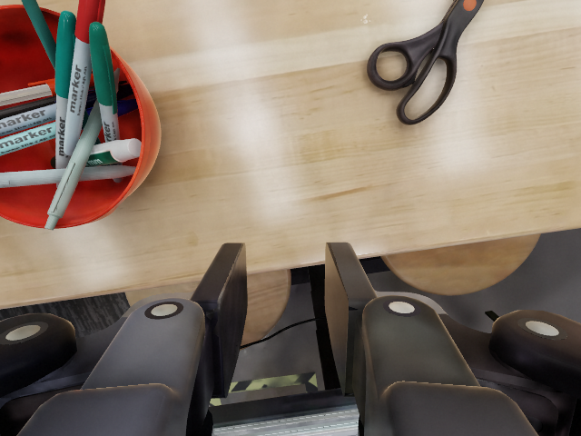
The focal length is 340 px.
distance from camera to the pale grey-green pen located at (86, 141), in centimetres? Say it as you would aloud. Twenty-five centimetres
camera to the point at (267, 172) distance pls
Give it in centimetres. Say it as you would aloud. Thirty-one centimetres
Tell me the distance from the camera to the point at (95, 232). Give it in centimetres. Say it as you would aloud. Thirty-two centimetres
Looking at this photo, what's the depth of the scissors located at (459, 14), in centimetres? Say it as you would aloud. Twenty-seven centimetres
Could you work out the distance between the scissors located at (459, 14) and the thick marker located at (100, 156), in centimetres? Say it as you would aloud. Thirty centimetres
